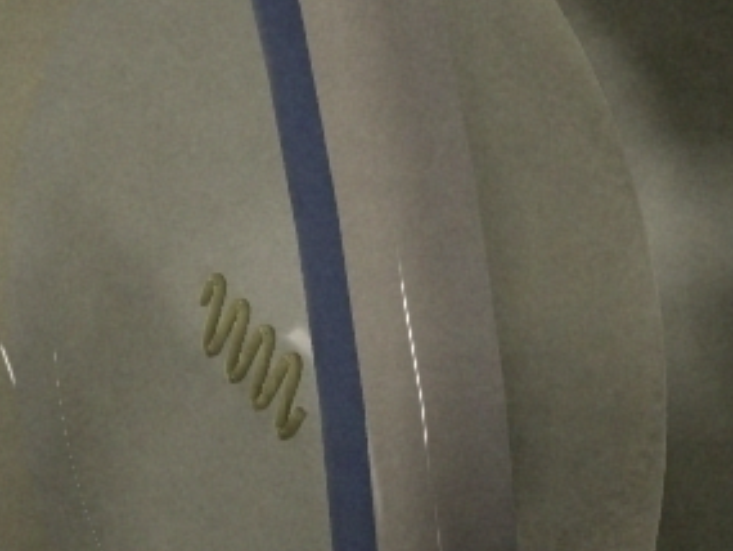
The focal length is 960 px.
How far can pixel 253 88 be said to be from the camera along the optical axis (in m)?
0.264

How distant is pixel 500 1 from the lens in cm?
13.5

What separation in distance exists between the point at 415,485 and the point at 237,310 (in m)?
0.222

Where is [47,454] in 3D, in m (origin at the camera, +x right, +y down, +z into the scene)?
(-0.113, 0.064, 0.351)

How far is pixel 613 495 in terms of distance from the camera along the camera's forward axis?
0.135 meters

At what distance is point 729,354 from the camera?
28.0 cm

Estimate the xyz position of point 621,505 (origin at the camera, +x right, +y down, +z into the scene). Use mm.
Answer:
(38, 34, 139)

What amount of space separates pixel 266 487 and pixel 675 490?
0.128m

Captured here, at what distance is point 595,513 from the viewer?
127 mm

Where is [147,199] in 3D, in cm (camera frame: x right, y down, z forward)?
(-6.6, -2.3, 30.3)

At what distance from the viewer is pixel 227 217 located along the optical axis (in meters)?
0.275

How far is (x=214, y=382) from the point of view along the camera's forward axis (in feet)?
0.927

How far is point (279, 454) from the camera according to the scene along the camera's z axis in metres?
0.263

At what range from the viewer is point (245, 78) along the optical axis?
0.267 metres

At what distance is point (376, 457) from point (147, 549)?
0.280m
